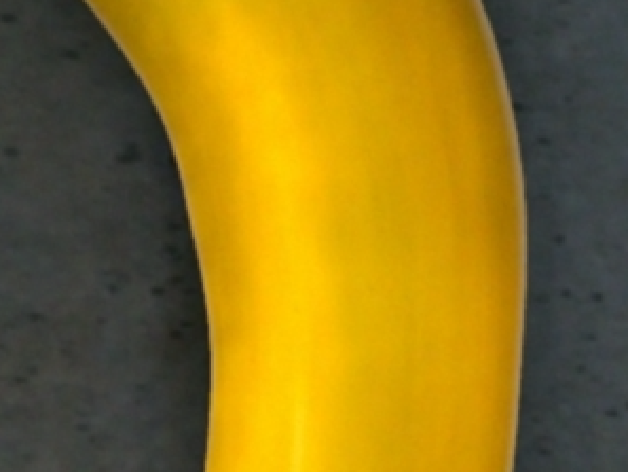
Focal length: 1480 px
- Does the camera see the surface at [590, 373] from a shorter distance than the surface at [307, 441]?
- no
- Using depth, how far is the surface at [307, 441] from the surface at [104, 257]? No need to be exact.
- ~5 cm
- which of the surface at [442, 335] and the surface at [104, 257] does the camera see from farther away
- the surface at [104, 257]
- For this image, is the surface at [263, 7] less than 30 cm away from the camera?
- yes
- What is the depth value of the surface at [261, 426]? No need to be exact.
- ~17 cm
